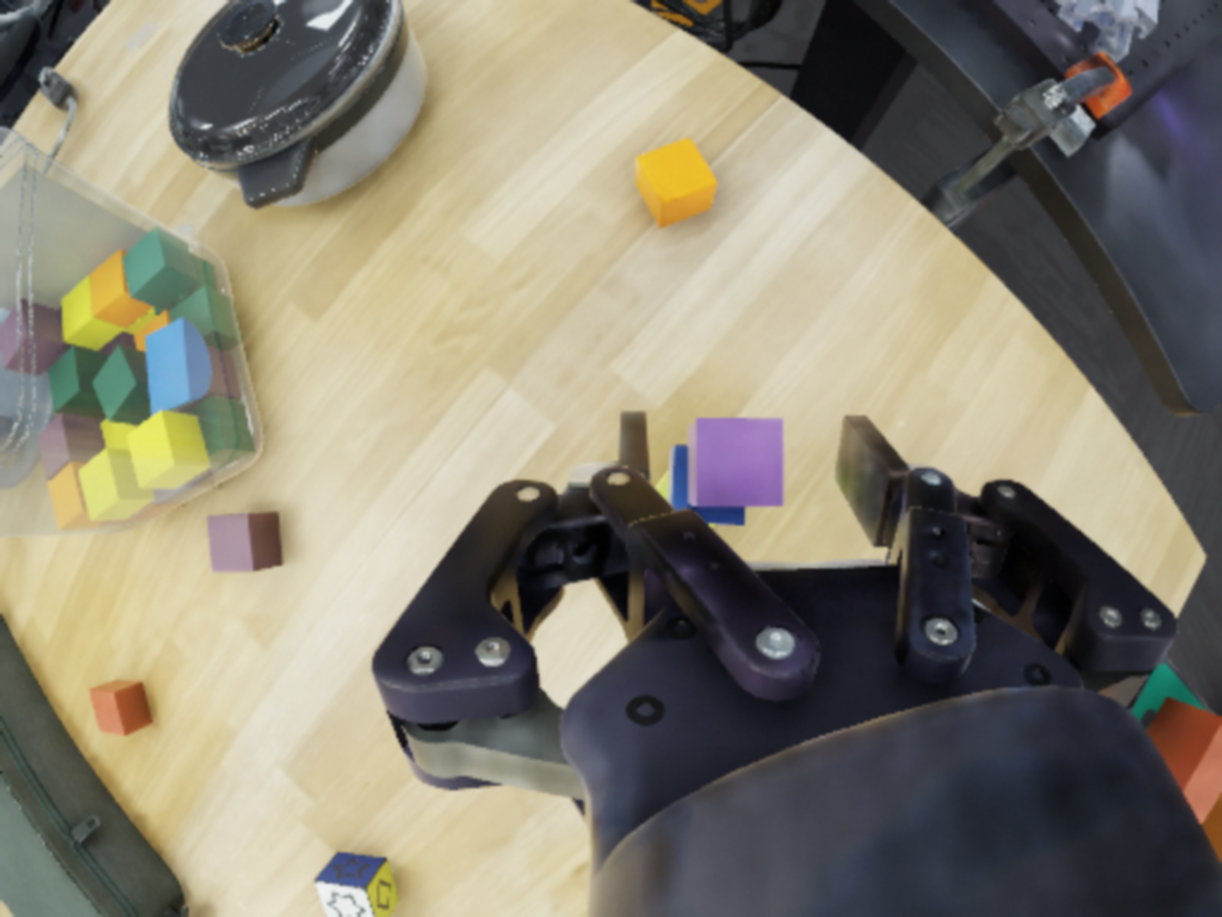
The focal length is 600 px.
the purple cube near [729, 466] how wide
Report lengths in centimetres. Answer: 2.8 centimetres
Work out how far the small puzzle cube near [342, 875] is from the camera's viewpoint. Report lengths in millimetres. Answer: 219 millimetres
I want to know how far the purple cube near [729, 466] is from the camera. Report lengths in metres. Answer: 0.167 metres
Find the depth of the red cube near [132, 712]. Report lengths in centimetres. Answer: 23.3 centimetres
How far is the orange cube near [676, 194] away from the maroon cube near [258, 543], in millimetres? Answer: 231 millimetres
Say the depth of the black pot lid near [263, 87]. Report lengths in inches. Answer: 7.2 inches
